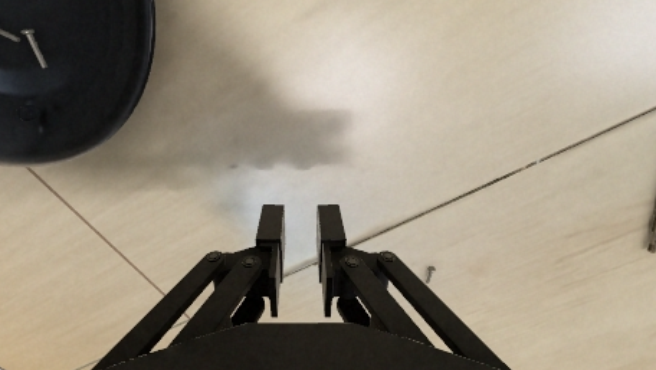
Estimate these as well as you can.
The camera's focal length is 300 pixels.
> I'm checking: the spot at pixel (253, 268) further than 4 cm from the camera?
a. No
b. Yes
b
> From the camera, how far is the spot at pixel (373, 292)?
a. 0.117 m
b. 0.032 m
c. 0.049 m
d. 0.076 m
d
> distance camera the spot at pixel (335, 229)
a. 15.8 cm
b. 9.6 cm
b
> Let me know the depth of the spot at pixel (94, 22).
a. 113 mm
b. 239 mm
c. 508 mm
a
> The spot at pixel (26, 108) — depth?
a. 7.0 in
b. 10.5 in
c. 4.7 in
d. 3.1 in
c
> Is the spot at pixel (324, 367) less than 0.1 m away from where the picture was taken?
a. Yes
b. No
a
